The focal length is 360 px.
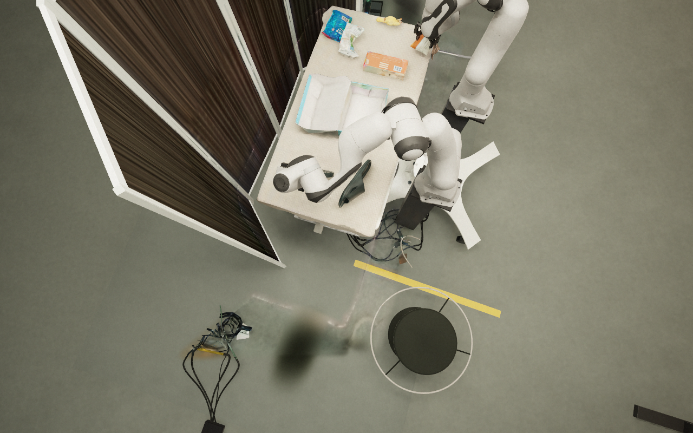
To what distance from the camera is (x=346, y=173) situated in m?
1.237

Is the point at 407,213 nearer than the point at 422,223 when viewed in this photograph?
Yes

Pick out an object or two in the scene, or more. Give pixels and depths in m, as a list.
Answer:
- dark green slide (358,185): 1.672 m
- orange box (381,61): 1.866 m

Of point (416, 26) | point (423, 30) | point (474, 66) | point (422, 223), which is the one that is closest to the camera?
point (474, 66)

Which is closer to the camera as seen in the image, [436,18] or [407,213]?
[436,18]

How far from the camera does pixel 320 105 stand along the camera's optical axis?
1.857 m

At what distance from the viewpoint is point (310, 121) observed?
184.5 cm

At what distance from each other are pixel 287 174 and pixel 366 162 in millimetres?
531

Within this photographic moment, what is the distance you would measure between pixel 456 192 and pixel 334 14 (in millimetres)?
1174

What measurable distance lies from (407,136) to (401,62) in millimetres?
923

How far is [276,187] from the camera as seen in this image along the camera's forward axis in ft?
4.305

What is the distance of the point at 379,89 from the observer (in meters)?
1.791

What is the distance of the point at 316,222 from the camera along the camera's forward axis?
2439mm

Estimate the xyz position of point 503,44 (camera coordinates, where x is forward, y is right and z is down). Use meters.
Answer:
(1.376, 0.600, -0.656)

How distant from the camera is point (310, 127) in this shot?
184.7cm

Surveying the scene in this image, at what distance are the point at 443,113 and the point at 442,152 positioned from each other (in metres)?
0.753

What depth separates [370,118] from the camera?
1128mm

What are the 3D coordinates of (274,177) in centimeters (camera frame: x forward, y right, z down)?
(130.3, -25.9, -14.2)
